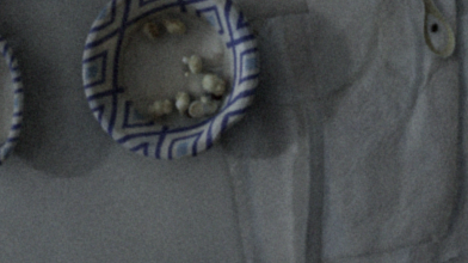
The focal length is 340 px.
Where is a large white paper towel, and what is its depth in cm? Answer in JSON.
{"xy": [277, 129], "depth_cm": 30.4}
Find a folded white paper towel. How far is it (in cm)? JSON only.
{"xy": [393, 171], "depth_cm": 31.0}
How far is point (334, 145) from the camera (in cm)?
30.7
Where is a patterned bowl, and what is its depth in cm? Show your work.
Position in the image: (128, 54)
Edges: (105, 130), (233, 2)
Span in pixels = √((233 − 105)² + (130 − 2)²) = 181 px
Actual span ≈ 14.9 cm
Depth = focal length × actual span ÷ span in pixels = 340 × 14.9 ÷ 181 = 28.0 cm
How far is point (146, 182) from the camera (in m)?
0.312
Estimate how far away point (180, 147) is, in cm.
27.3
